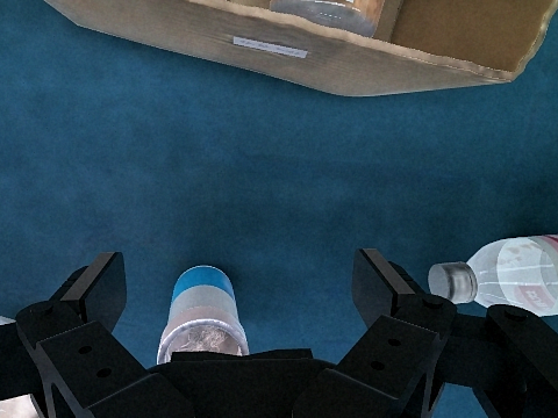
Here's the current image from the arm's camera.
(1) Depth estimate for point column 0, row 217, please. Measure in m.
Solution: roughly 0.282 m
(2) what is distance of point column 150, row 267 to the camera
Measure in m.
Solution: roughly 0.309 m
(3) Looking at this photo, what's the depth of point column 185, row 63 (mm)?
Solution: roughly 283 mm
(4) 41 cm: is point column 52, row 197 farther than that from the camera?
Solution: no
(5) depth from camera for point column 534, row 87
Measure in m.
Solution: roughly 0.333 m
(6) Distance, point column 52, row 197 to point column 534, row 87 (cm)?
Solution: roughly 38.7 cm
